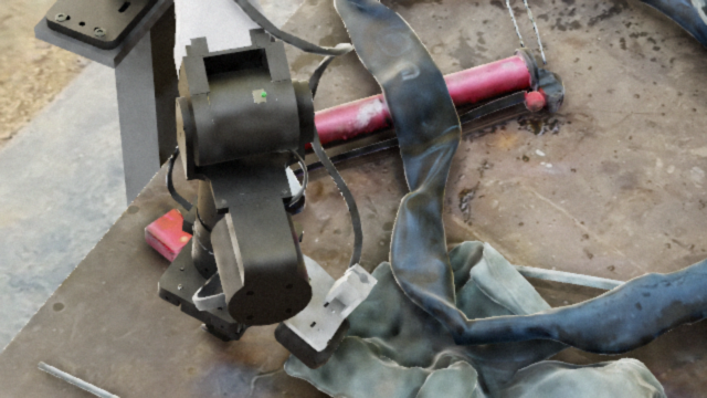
need distance the red hand pump near (468, 83) to the black rubber inner tube near (424, 251)
Measure in centimetres. Return JSON. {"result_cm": 19}
What's the depth of the red hand pump near (468, 83) in this frame? Measure in centimetres. Return JSON. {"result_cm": 174}
Depth comparison between the surface at (254, 76) and the black rubber inner tube near (424, 251): which is farther? Return JSON. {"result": "black rubber inner tube near (424, 251)"}
Can you tell how far the surface at (356, 82) is from the camera? Measure in centimetres. Return JSON. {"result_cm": 178}
Give the depth of the surface at (231, 241) relative to the camera. Measure in centimetres. Return JSON. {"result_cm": 139}
What is the depth value of the surface at (135, 379)? Measure in centimetres. Return JSON. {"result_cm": 157}
Depth reading at the surface at (484, 386)? Measure in centimetres. Return JSON. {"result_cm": 154}
